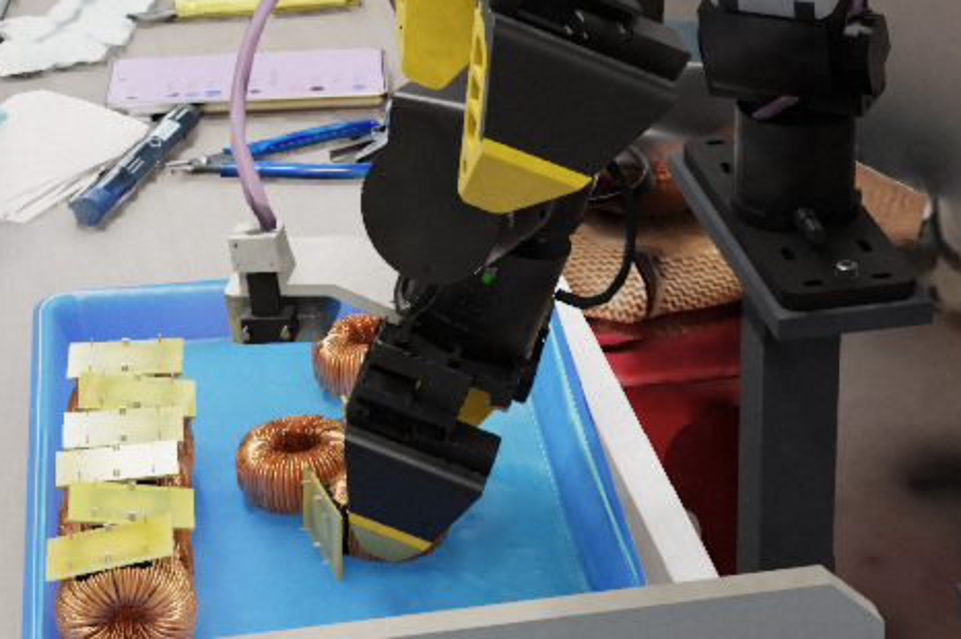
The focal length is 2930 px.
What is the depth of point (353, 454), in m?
1.164
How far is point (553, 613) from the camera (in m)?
0.957
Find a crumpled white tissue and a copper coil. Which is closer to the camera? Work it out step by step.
Crumpled white tissue: at (108, 29), depth: about 180.8 cm
Copper coil: at (153, 594), depth: about 114.3 cm
Comparison: 114.3 < 180.8
Closer to the camera: copper coil
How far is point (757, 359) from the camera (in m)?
1.551
